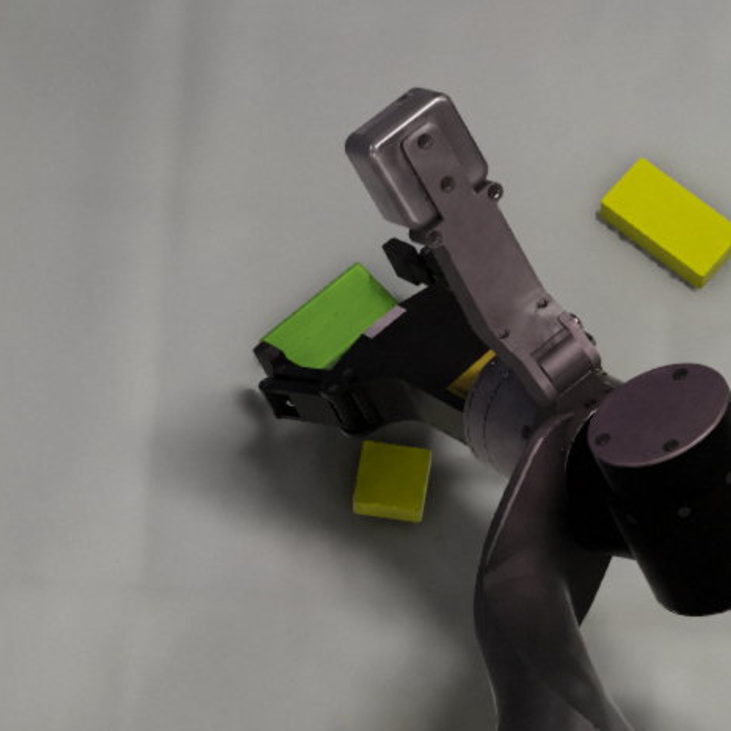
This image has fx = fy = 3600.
I'd like the distance from the camera to the yellow long block located at column 680, row 217. Answer: 164 centimetres
what's the real distance the yellow square block located at column 402, row 496 to the yellow long block located at column 680, row 217 Answer: 19 centimetres
How far off is the spot at column 422, row 466 from whoever took this picture? Answer: 159 centimetres
